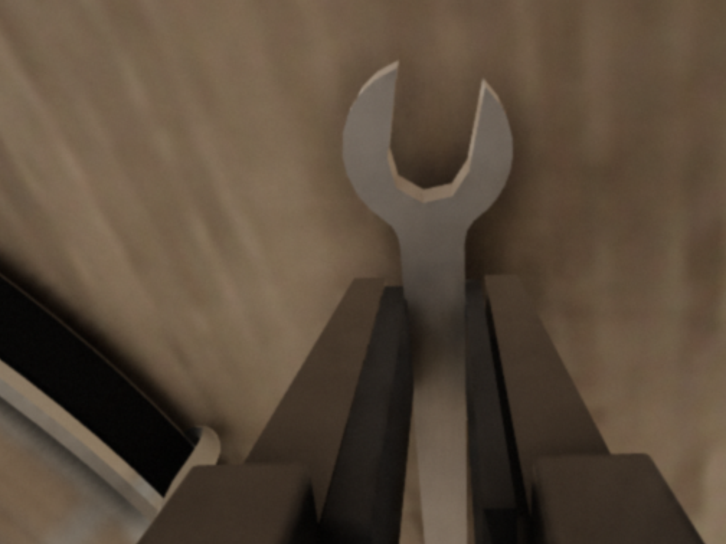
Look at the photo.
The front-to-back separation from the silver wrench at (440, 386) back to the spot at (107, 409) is 3.5 cm.
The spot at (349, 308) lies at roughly 6.5 cm from the camera.
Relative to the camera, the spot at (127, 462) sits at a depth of 10.9 cm.
